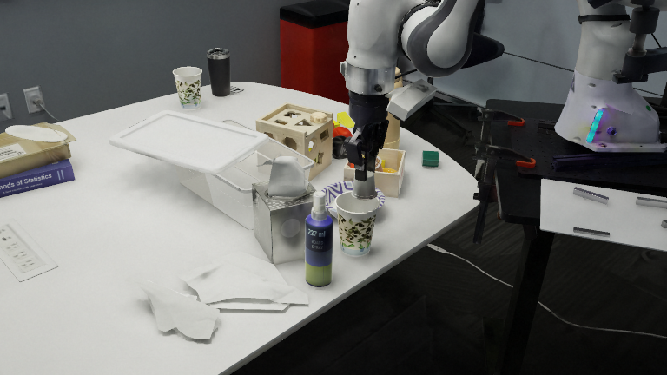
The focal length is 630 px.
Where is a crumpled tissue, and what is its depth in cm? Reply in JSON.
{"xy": [165, 300], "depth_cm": 108.6}
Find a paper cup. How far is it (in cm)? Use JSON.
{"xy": [354, 218], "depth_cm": 121.2}
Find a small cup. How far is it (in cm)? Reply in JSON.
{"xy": [361, 192], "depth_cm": 120.2}
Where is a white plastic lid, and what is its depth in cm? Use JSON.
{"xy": [219, 148], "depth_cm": 141.0}
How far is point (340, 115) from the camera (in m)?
1.85
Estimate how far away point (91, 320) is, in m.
1.09
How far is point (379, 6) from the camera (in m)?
1.01
